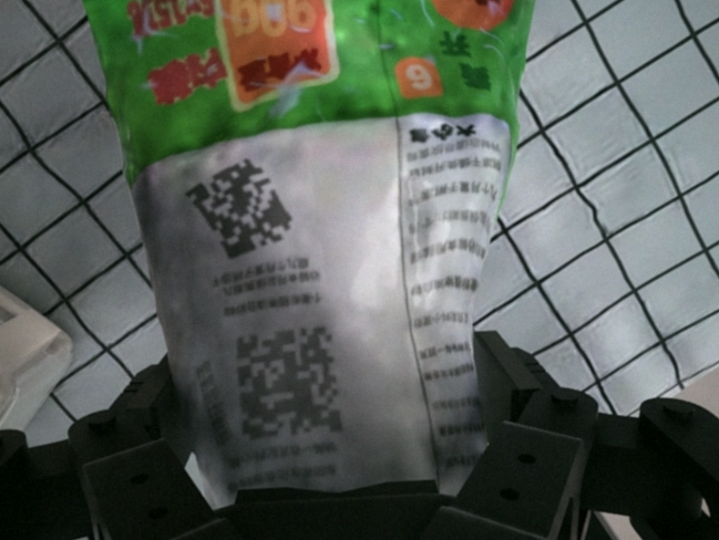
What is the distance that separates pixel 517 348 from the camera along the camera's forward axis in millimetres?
145

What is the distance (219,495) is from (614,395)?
0.313m

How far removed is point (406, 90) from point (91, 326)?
11.31 inches

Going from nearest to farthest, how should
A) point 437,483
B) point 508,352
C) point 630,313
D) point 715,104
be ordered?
point 437,483 < point 508,352 < point 715,104 < point 630,313

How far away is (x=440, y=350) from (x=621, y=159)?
0.255 m

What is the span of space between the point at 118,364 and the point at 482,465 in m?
0.313

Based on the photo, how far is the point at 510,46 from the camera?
12.6 cm

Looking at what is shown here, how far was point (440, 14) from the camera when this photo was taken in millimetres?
122

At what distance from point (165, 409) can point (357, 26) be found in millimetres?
91

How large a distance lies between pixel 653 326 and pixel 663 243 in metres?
0.052

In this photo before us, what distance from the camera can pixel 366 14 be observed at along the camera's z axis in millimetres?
120

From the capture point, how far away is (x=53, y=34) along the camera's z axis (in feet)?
0.963

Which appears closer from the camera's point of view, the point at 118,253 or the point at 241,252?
the point at 241,252

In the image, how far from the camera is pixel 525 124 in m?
0.314

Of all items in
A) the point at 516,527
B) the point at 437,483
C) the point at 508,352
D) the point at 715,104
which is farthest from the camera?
the point at 715,104

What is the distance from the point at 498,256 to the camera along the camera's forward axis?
0.334 m

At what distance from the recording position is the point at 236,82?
117 millimetres

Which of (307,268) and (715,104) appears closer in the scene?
(307,268)

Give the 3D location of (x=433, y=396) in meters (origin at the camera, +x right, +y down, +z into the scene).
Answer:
(0.015, 0.025, 0.112)

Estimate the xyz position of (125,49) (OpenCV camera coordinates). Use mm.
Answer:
(-53, -50, 125)

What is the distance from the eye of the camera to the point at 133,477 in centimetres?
7.9

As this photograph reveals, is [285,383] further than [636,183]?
No

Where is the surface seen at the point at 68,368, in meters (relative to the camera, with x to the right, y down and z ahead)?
(-0.178, 0.061, 0.339)
